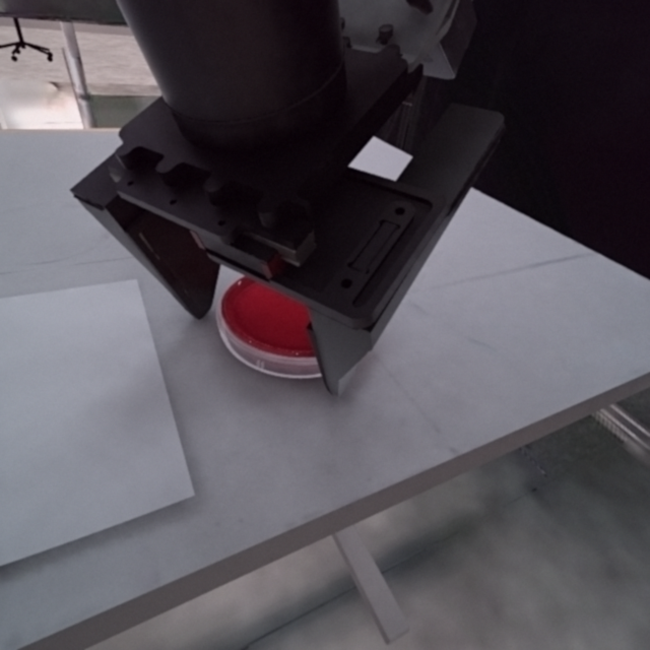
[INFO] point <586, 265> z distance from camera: 326 mm.
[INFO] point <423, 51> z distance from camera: 142 mm.
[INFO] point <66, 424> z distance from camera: 161 mm.
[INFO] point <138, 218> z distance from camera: 170 mm.
